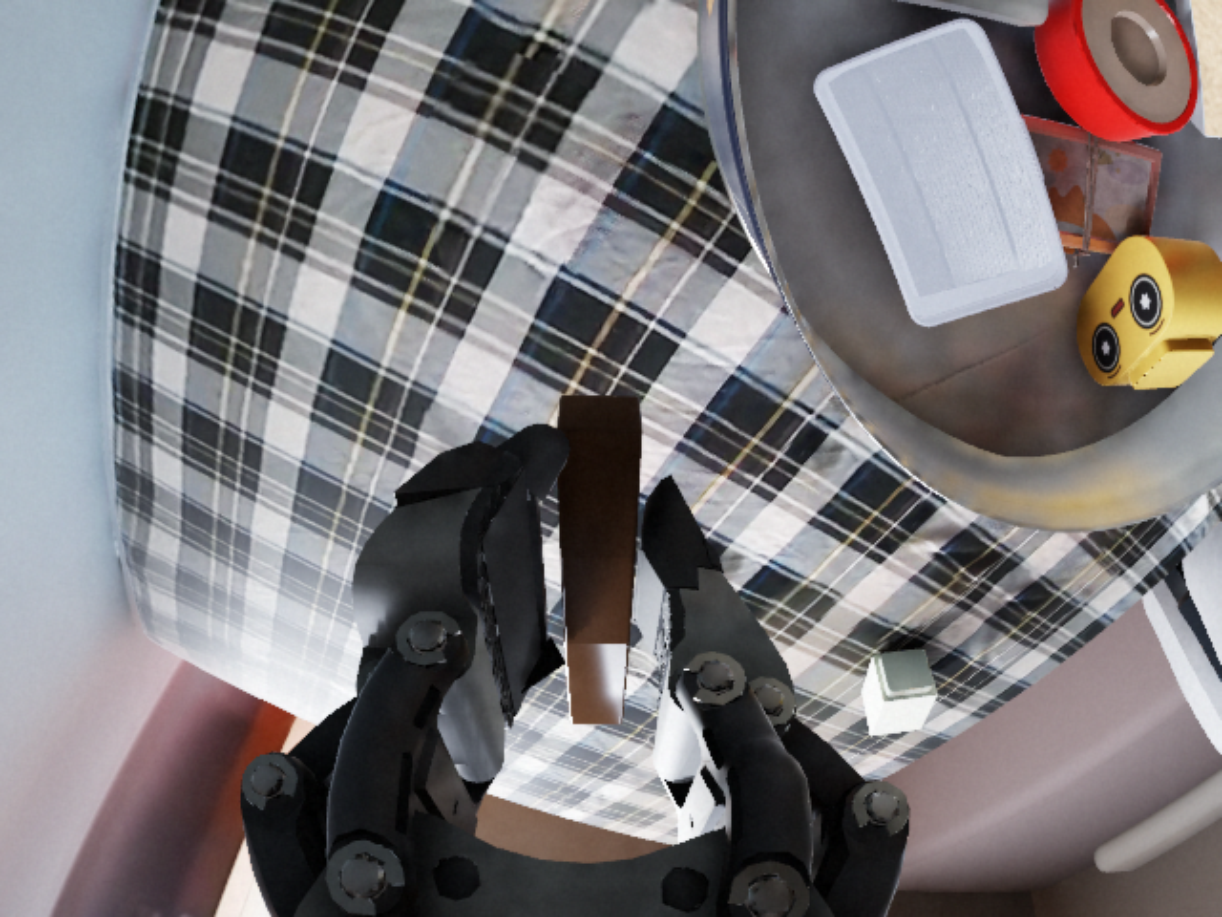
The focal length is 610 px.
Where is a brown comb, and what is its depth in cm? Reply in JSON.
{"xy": [587, 600], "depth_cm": 12.1}
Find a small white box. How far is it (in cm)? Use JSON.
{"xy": [898, 705], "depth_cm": 27.1}
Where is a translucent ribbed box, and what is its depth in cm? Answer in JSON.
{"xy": [984, 226], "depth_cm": 13.4}
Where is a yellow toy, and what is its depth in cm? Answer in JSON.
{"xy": [1152, 342], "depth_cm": 13.3}
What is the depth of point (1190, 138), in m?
0.126
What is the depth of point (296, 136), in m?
0.171
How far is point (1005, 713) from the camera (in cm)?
125.6
